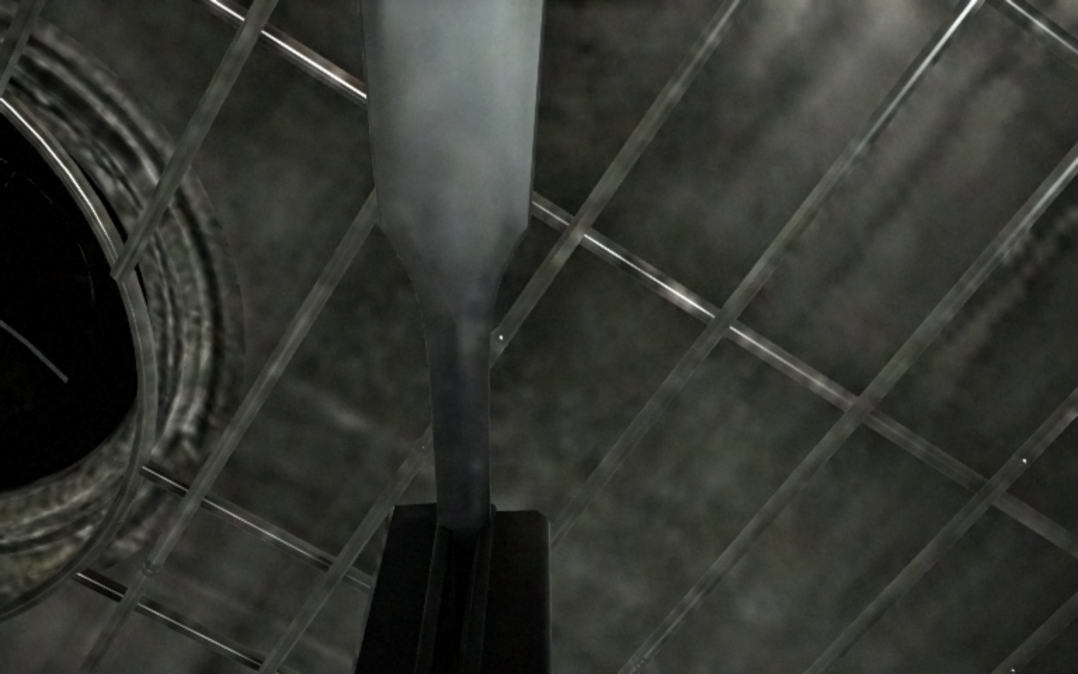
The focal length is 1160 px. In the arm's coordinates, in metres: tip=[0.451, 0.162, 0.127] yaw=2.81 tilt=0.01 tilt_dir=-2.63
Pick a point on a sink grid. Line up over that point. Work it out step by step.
Sink grid: at (942, 542)
Spot straight below the gripper: (490, 344)
Error right in the picture ~ 0.074 m
Error up in the picture ~ -0.034 m
Picture right, in the arm's axes = (cos(yaw), sin(yaw)) = (cos(2.81), sin(2.81)) = (-0.946, 0.326)
Picture up, in the arm's axes = (-sin(yaw), cos(yaw)) = (-0.326, -0.946)
Move = error right * picture right + error up * picture up = 0.074 * (-0.946, 0.326) + (-0.034) * (-0.326, -0.946) = (-0.059, 0.056) m
Target = tip + move = (0.451, 0.162) + (-0.059, 0.056) = (0.392, 0.218) m
Length of the move = sqrt((-0.059)**2 + 0.056**2) = 0.081 m
Lined up before the move (within 0.02 m)? 0.081 >= 0.02, so no
